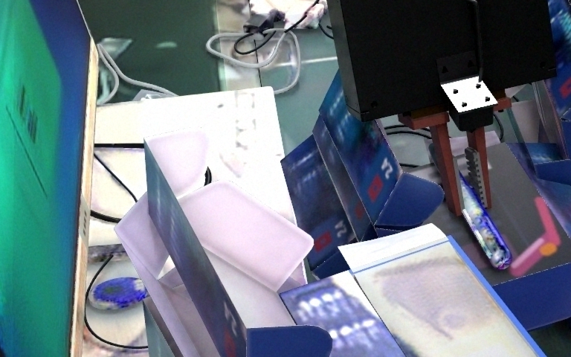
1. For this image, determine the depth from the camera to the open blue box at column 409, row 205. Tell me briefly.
Depth: 80 cm.
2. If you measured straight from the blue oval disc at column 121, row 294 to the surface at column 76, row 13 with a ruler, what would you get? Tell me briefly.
Close to 28 cm.
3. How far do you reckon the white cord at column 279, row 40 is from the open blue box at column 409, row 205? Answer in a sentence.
That's roughly 59 cm.
